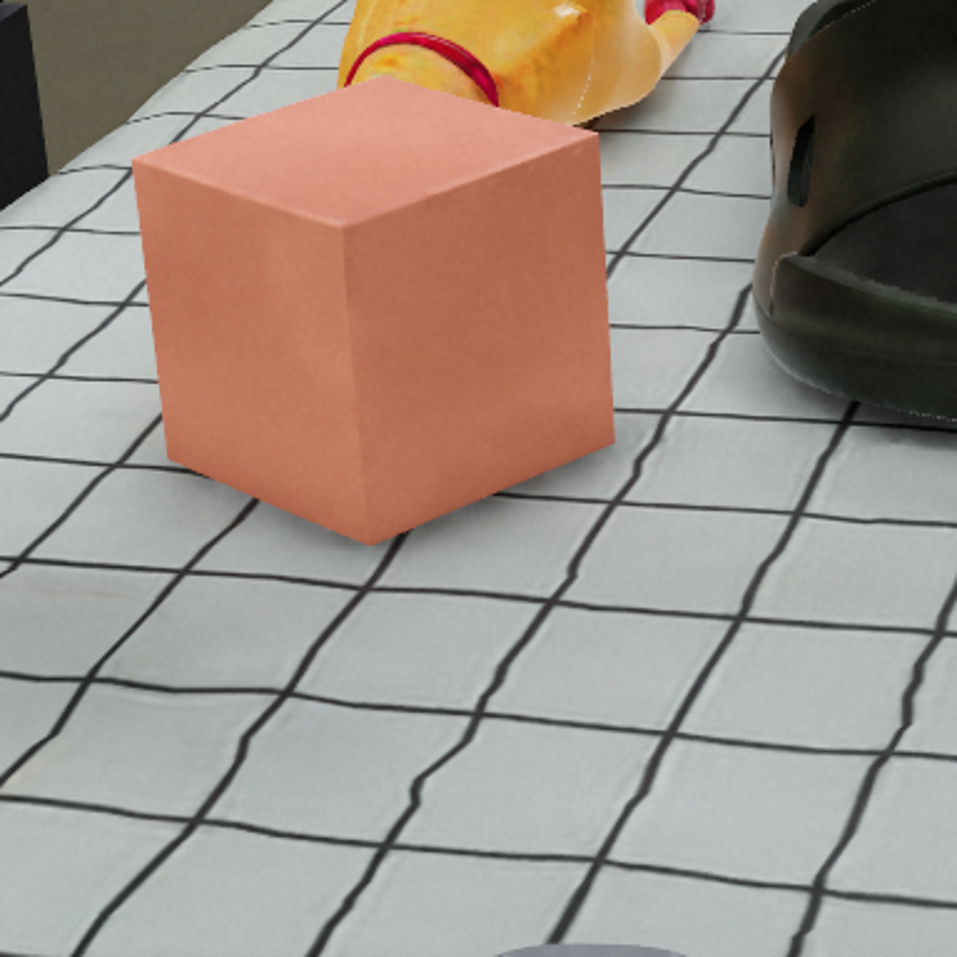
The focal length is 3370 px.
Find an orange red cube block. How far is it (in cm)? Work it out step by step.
Position in the image: (427, 325)
Endpoints: (152, 337), (607, 282)
Size in pixels = sqrt((607 - 152)^2 + (337 - 282)^2) = 458 px
True size ≈ 9.6 cm
Depth = focal length * true size / size in pixels = 3370 * 9.6 / 458 = 70.6 cm
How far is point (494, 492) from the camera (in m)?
0.70
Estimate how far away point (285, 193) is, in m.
0.67
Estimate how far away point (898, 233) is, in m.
0.79
